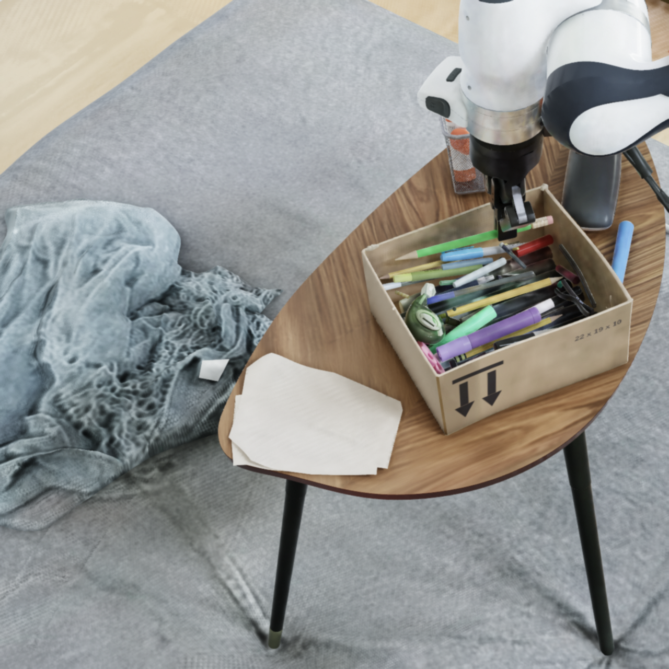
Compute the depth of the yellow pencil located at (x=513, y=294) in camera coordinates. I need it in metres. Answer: 1.54 meters
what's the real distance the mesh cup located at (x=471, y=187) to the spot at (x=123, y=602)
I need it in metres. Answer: 0.74 meters
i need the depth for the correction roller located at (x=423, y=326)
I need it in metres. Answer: 1.51 meters
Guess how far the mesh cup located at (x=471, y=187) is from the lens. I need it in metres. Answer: 1.73 meters
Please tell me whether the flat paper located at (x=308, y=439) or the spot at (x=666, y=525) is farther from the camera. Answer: the spot at (x=666, y=525)
